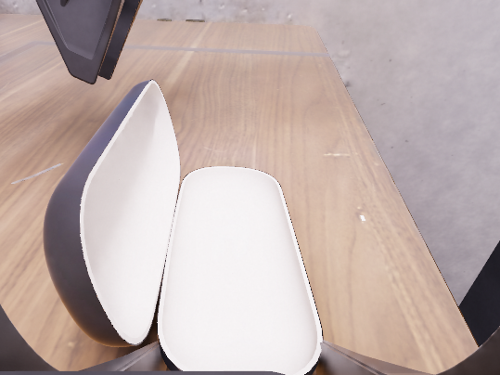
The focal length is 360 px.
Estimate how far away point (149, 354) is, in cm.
12.2
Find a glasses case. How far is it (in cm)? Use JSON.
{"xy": [241, 254], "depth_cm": 20.7}
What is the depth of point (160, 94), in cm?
23.3
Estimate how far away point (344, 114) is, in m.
0.383
